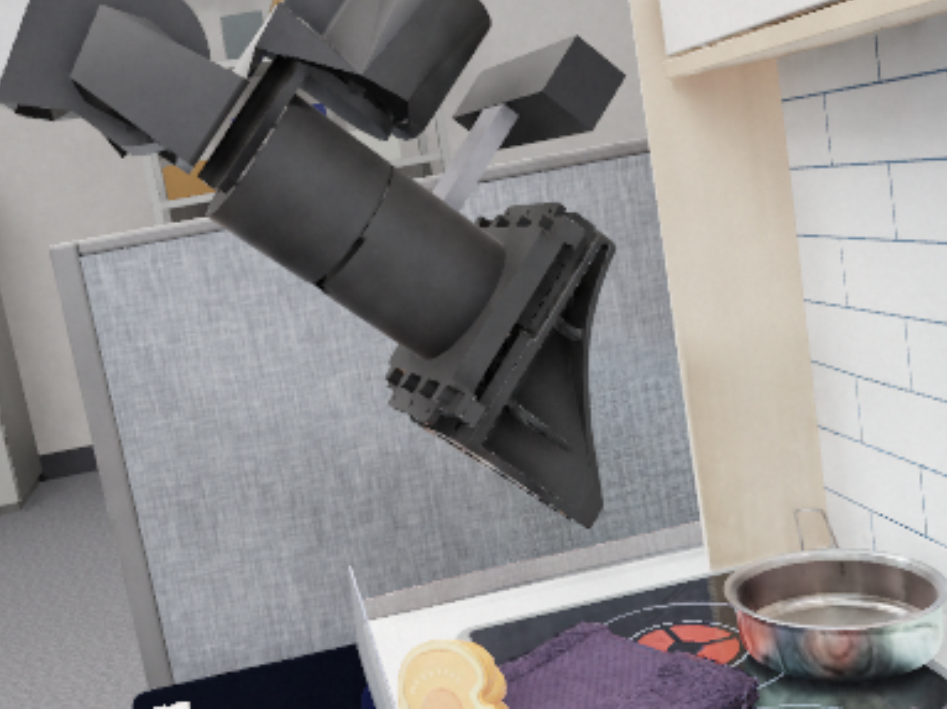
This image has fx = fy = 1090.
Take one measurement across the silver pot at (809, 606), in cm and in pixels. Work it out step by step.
True size ≈ 9.6 cm
Opposite edges: (747, 563), (931, 659)
Apparent size = √((931 - 747)² + (659 - 563)²) = 208 px
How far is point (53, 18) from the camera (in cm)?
36.5
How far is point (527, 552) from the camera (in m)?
0.750
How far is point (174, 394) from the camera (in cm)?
70.3
